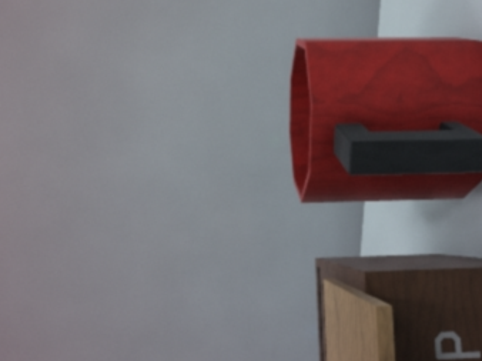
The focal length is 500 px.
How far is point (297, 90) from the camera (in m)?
0.331
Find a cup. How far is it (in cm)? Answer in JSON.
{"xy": [384, 149], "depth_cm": 22.0}
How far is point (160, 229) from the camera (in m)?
0.527
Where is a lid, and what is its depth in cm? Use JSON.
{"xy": [351, 334], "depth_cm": 20.7}
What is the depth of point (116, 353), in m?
0.579
